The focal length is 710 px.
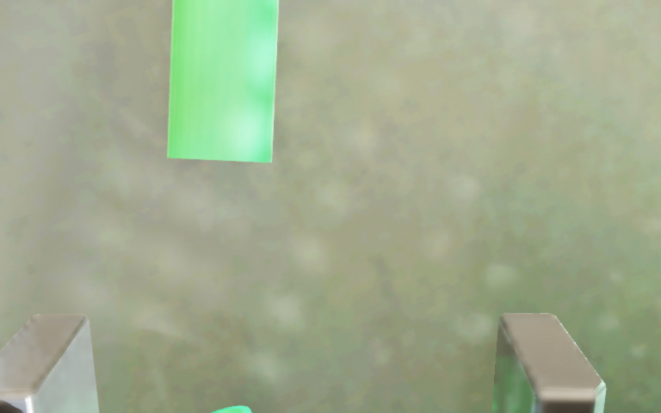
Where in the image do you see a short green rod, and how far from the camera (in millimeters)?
[203,33], 193 millimeters

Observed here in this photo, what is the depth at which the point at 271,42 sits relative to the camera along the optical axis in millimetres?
202

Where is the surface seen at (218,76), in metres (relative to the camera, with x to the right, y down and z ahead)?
(-0.030, -0.035, 0.193)

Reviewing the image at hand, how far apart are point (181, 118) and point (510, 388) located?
0.446ft

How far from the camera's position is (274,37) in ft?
0.668

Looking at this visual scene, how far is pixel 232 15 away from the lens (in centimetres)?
19.3

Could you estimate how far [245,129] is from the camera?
0.197m

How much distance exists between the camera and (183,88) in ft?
0.643

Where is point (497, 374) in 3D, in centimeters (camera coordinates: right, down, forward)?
(2.2, 2.2, 9.4)

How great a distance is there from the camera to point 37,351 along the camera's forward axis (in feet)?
0.272

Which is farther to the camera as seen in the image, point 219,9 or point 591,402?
point 219,9

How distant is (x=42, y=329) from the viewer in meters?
0.088

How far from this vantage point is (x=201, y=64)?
7.61 inches

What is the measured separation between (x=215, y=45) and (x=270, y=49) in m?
0.017

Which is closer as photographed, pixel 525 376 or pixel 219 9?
pixel 525 376

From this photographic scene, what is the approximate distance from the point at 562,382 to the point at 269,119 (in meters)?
0.142

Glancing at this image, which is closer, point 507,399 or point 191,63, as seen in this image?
point 507,399

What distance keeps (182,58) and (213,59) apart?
0.033 feet
